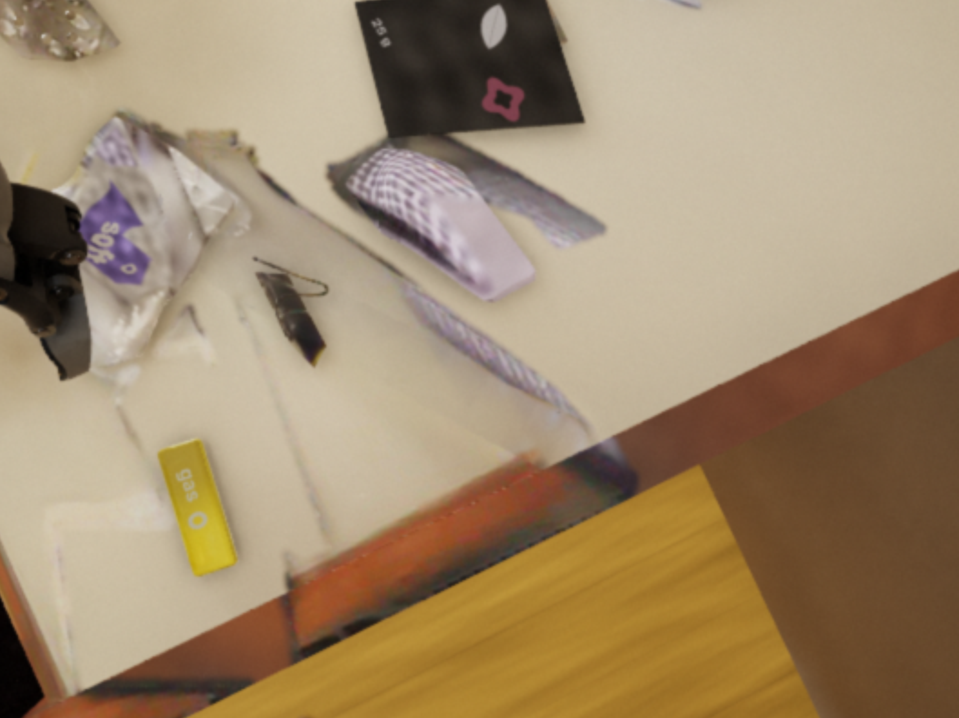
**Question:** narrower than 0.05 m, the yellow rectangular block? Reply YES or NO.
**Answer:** YES.

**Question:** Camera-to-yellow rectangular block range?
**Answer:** Around 0.416 m.

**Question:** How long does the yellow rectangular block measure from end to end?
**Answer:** Around 0.061 m.

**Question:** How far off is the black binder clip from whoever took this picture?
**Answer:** Around 0.436 m.

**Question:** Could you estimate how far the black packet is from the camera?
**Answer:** Around 0.459 m.

